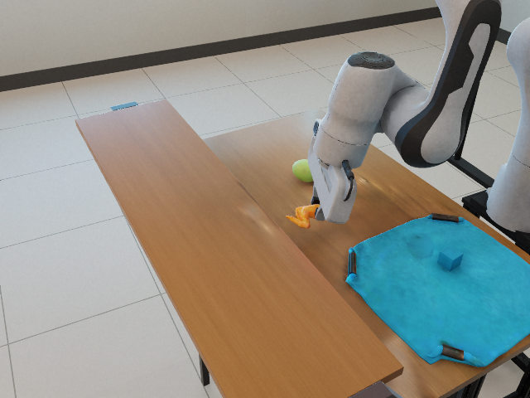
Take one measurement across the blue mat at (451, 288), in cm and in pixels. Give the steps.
Physical size ≈ 29.8 cm
Opposite edges: (390, 229), (512, 347)
Size in the image = √((512 - 390)² + (347 - 229)²) = 170 px
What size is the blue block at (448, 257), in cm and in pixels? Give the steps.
Physical size ≈ 4.6 cm
Opposite edges: (439, 251), (460, 265)
Size in the image = √((460 - 439)² + (265 - 251)²) = 25 px
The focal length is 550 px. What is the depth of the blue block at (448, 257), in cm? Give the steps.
Depth = focal length · physical size / size in the image = 550 · 4.6 / 25 = 101.2 cm
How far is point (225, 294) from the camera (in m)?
0.727
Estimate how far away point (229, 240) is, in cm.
81.8
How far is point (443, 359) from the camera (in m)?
0.797
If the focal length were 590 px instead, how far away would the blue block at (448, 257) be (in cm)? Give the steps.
Depth = focal length · physical size / size in the image = 590 · 4.6 / 25 = 108.6 cm
